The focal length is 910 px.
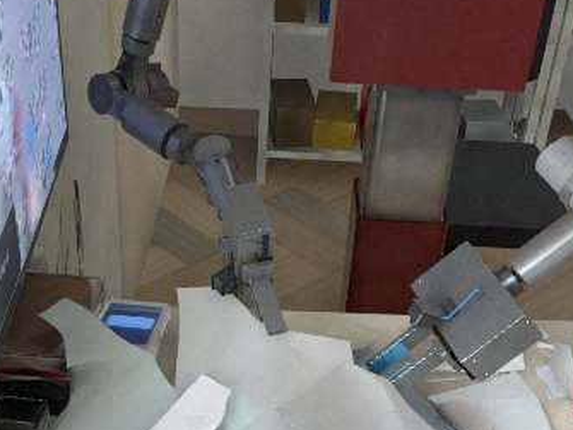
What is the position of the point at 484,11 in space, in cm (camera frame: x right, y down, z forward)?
(25.3, -26.0, 121.4)

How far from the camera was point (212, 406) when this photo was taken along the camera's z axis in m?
0.956

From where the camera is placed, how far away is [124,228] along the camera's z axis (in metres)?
2.338

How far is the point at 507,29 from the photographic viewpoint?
48.28 inches

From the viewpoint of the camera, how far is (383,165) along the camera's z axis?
135.8 centimetres

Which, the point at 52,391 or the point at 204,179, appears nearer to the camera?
the point at 52,391

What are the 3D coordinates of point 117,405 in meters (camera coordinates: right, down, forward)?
(-0.183, 0.205, 0.969)

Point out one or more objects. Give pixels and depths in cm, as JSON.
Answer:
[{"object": "large white paper offcut", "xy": [296, 364], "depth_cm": 102.0}, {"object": "flat white paper offcut", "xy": [483, 408], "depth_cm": 107.2}]

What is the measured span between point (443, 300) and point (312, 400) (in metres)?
0.193

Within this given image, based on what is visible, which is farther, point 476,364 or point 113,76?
point 113,76

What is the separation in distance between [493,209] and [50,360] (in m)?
1.306

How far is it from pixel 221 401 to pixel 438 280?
11.39 inches

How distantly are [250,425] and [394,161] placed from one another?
53.6 cm

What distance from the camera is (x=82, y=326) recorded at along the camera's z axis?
1037 mm

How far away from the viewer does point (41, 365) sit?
102.9 centimetres

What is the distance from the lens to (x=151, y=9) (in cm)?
133.6

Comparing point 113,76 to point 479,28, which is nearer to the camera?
point 479,28

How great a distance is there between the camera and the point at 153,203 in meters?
2.889
